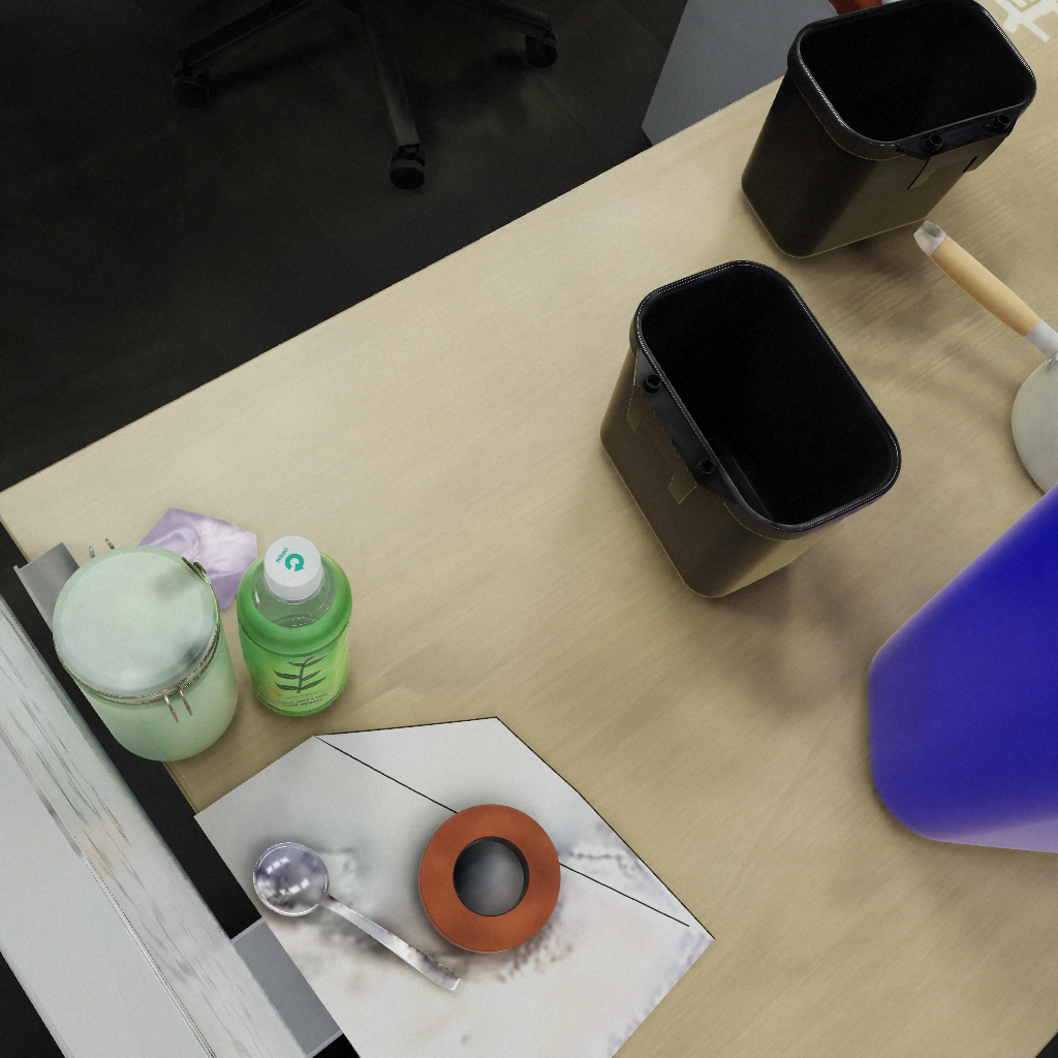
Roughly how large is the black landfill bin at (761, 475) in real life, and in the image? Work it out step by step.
Actual span ≈ 20.0 cm
Edge pixels: (646, 294), (813, 543)
Span in the image = √((813 - 646)² + (543 - 294)²) = 300 px
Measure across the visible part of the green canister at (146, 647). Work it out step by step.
Actual span ≈ 8.6 cm
Edge pixels: (64, 667), (223, 629)
Span in the image = √((223 - 64)² + (667 - 629)²) = 163 px
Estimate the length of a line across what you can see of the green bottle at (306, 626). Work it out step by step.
Actual span ≈ 6.3 cm
Edge pixels: (237, 626), (350, 626)
Span in the image = 350 - 237 = 113 px
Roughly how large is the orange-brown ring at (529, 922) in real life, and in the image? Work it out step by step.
Actual span ≈ 9.2 cm
Edge pixels: (489, 803), (489, 952)
Span in the image = 952 - 803 = 149 px
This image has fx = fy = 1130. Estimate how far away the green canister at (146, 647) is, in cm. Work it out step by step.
Depth = focal length · actual span / span in the image = 1130 · 8.6 / 163 = 59.6 cm
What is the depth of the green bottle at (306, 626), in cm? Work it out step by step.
Depth = focal length · actual span / span in the image = 1130 · 6.3 / 113 = 63.0 cm
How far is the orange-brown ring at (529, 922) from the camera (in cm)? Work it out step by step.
Depth = focal length · actual span / span in the image = 1130 · 9.2 / 149 = 69.8 cm
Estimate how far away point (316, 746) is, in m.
0.76
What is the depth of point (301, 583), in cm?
59.0
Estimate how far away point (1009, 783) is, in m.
0.65
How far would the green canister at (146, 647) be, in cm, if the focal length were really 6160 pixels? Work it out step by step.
Depth = focal length · actual span / span in the image = 6160 · 8.6 / 163 = 325.0 cm
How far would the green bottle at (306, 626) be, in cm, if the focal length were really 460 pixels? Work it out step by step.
Depth = focal length · actual span / span in the image = 460 · 6.3 / 113 = 25.6 cm
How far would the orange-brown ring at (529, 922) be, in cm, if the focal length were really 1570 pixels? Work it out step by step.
Depth = focal length · actual span / span in the image = 1570 · 9.2 / 149 = 96.9 cm
